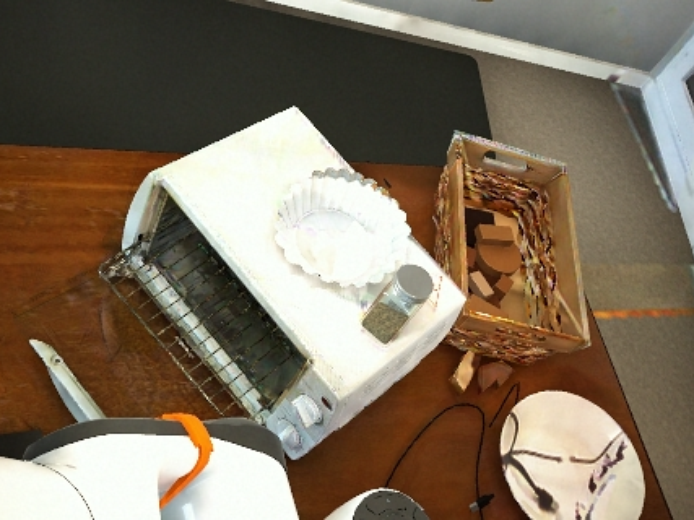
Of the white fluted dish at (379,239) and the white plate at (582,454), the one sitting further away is the white plate.
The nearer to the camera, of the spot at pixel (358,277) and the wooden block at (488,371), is the spot at pixel (358,277).
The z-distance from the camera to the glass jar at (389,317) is 0.96 metres.
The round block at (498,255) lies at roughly 1.34 metres from the camera.
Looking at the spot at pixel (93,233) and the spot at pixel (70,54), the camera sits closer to the spot at pixel (93,233).
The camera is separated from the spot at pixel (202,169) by 1.04 metres.
